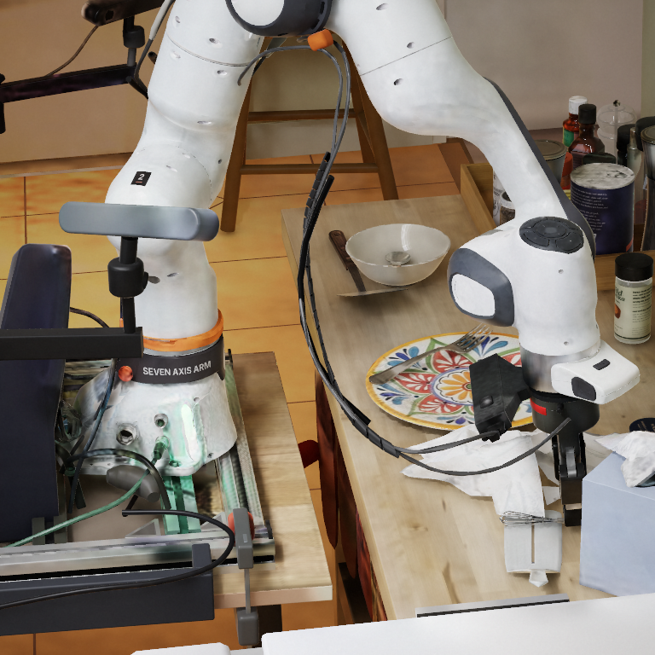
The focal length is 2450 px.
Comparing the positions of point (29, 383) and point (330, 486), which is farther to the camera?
point (330, 486)

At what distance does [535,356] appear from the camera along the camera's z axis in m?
2.640

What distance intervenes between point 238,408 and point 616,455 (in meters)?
0.640

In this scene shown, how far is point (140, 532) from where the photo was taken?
285.3cm

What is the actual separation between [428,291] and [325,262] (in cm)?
17.6

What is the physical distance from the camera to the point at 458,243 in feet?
11.408

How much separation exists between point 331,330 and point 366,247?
0.202 metres

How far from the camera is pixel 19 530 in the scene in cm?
287.9

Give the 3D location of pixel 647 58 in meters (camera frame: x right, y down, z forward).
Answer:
(0.464, -0.390, 3.553)

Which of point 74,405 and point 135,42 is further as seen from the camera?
point 135,42

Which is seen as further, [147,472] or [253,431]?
[253,431]

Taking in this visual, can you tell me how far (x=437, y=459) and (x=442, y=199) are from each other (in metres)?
0.848

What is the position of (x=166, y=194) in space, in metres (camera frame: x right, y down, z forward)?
(-0.182, -0.150, 2.776)

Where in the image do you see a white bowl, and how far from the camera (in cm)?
(363, 246), 339.7 cm

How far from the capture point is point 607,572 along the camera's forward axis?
263.0 centimetres

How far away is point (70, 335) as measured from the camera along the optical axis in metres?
2.318

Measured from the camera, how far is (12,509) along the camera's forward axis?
2.867 meters

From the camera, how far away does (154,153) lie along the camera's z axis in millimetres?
2841
